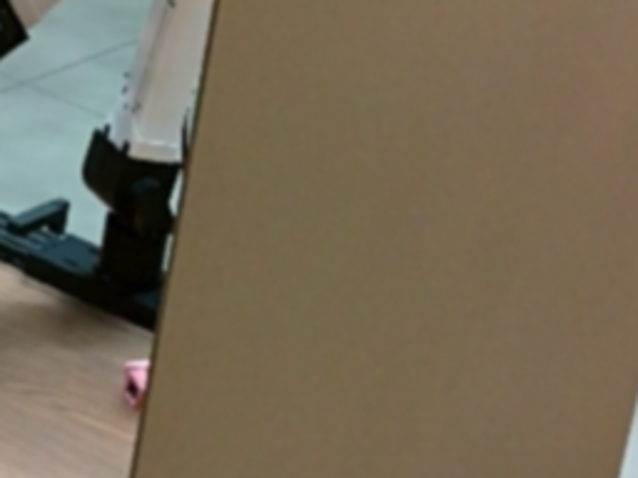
- depth of point <115, 123>
- approx. 3.56 meters
- Checking: how far is point <26, 309> from my camera right now?
- approx. 3.60 meters
- camera to point <522, 429> distance pls
- approx. 3.22 meters
- How far from the camera would you say point <295, 409> is?
- approx. 2.87 meters
- What is the distance between point <267, 434> and point <26, 309>, measured point to point?
- approx. 0.80 meters
- How far apart are point <242, 304> and point <522, 429> in real space, point to point?
- approx. 0.54 meters
- How far is point <557, 407> to point <115, 123>?
- approx. 0.55 meters
